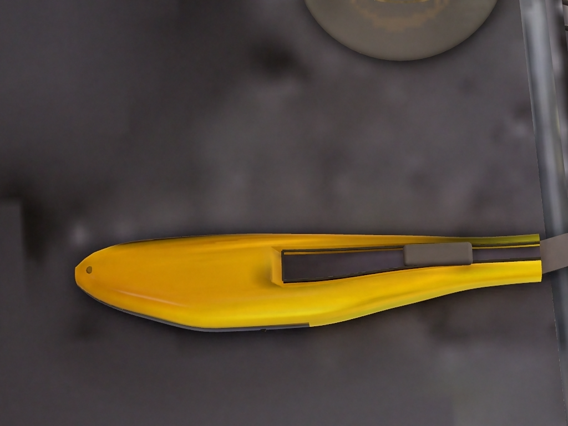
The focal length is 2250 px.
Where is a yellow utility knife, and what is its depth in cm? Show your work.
Location: (141, 275)
Edges: (76, 283), (535, 281)
Apparent size = sqrt((535 - 76)**2 + (283 - 281)**2) = 459 px
Physical size ~ 12.0 cm
Distance = focal length * physical size / apparent size = 2250 * 12.0 / 459 = 58.8 cm
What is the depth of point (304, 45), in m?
0.615
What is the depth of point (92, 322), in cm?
60.1
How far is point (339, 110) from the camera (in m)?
0.611
